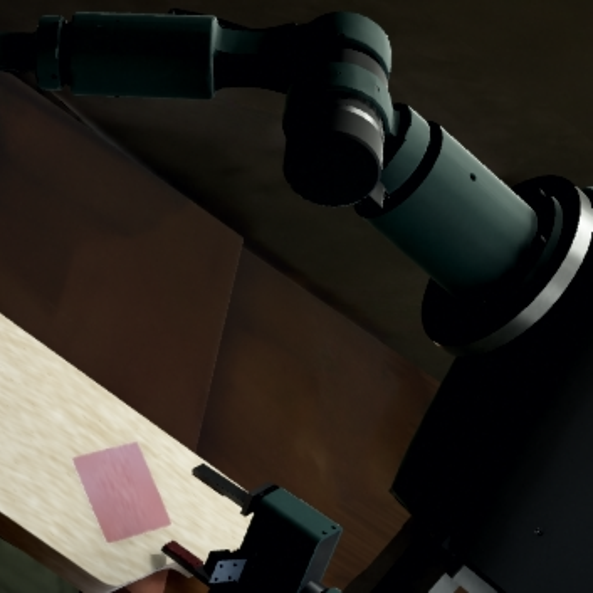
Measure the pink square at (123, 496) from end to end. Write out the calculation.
Physical span ≈ 9.0 cm
Endpoints: (104, 449), (139, 533)
Span in the image = √((139 - 104)² + (533 - 449)²) = 91 px
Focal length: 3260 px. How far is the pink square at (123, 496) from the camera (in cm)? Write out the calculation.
Depth = focal length · physical span / span in the image = 3260 · 9.0 / 91 = 322.4 cm
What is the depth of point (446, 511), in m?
2.576
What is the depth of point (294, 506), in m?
3.097
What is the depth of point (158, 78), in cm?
253.9
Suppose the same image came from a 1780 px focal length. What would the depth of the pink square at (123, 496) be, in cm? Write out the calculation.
Depth = focal length · physical span / span in the image = 1780 · 9.0 / 91 = 176.0 cm
